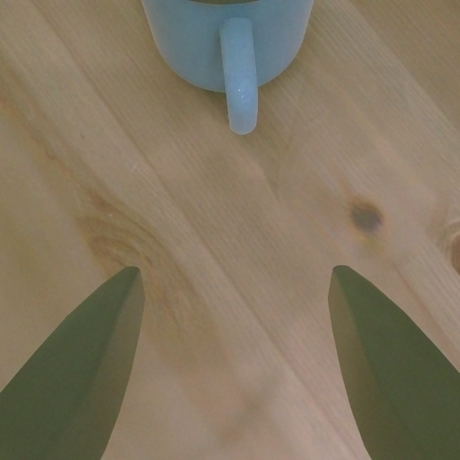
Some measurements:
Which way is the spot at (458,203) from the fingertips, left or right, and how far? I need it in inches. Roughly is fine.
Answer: 5 right
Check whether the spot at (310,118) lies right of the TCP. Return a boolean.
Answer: True
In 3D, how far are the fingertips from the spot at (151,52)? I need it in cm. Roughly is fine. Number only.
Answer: 16
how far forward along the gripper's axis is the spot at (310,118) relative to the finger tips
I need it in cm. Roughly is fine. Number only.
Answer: 13
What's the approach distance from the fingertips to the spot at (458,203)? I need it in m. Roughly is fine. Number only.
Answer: 0.10
